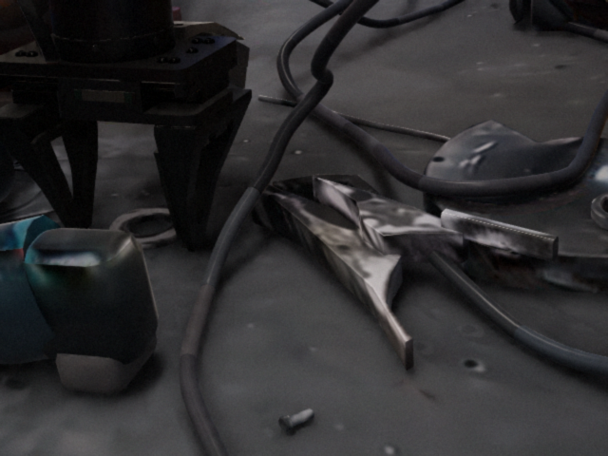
> If I'm looking through this camera, how far away is the grey cable at pixel column 589, row 140? Answer in a sentence.
The camera depth at the grey cable at pixel column 589, row 140 is 589 mm.
> If I'm looking through this camera, how far away is the dark cable at pixel column 414, row 16? Answer in a sentence.
The camera depth at the dark cable at pixel column 414, row 16 is 861 mm.
> If I'm looking through this camera, how far away is pixel column 593, row 82? Answer in a sentence.
The camera depth at pixel column 593, row 82 is 739 mm.
> If I'm looking through this camera, how far away is pixel column 231, row 45? Answer in a sentence.
The camera depth at pixel column 231, row 45 is 553 mm.
> If I'm looking through this camera, how far away is pixel column 531, row 223? Answer in a sentence.
The camera depth at pixel column 531, row 223 is 532 mm.
> If I'm looking through this camera, how far away is the screw at pixel column 300, row 418? Answer in a sentence.
The camera depth at the screw at pixel column 300, row 418 is 440 mm.
> Distance of the thin dark grey rod at pixel column 422, row 133 from the lens? Answer in a sentence.
The distance between the lens and the thin dark grey rod at pixel column 422, row 133 is 676 mm.
> How much distance separates the camera from pixel column 26, row 373? Answer in a sentence.
The z-distance from the camera to pixel column 26, row 373 is 489 mm.
